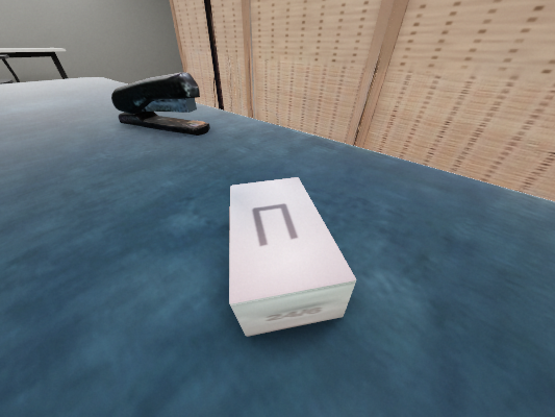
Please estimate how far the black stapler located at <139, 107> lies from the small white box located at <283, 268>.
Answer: About 0.267 m apart.
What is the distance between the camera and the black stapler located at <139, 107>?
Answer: The depth is 0.225 m.
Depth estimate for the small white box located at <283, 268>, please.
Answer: Looks like 0.060 m.
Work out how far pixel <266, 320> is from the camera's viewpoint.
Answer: About 0.064 m from the camera.
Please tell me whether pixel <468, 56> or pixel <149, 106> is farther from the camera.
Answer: Pixel <468, 56>.
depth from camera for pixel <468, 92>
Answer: That's 0.482 m.
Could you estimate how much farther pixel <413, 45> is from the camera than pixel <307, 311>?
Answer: Depth difference is 0.435 m.
